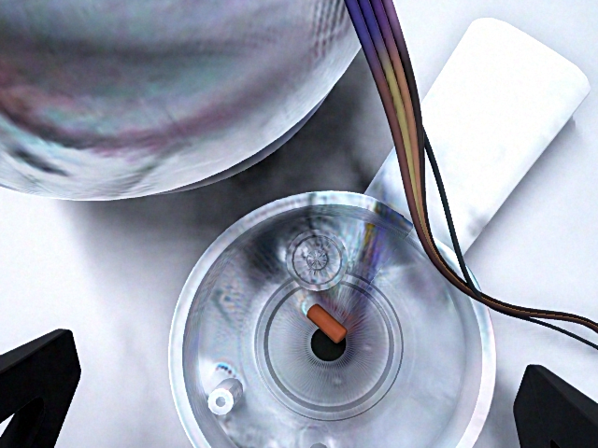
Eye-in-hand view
Operator: Verify: TCP axis passes within 5 cm of the spot at pixel 488,19.
[A] Yes
[B] No
Robot: B
Operator: Where does the spot at pixel 443,170 sit laterally compared with the fingertips?
[A] 3.7 cm to the left
[B] 3.7 cm to the right
Robot: B
Operator: Is the spot at pixel 101,210 left or right of the gripper, and by how much?
[A] 6.4 cm to the left
[B] 6.4 cm to the right
Robot: A
